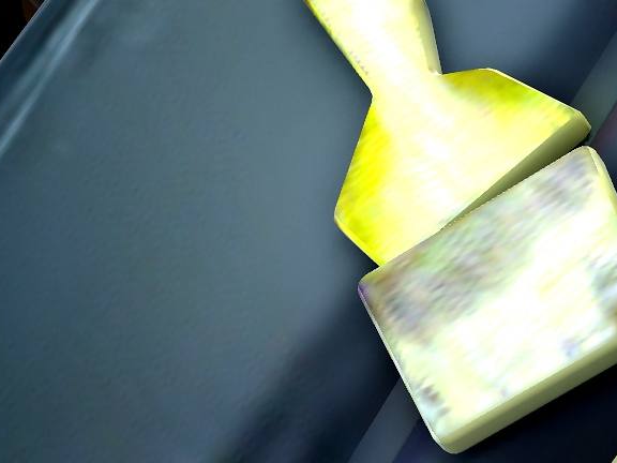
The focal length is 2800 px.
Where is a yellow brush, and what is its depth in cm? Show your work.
Location: (477, 313)
Edges: (350, 239), (573, 148)
Size in pixels = √((573 − 350)² + (239 − 148)²) = 241 px
Actual size ≈ 5.9 cm
Depth = focal length × actual size / size in pixels = 2800 × 5.9 / 241 = 68.5 cm
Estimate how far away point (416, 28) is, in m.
0.71
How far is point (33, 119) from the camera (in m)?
0.76
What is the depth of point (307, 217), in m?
0.72
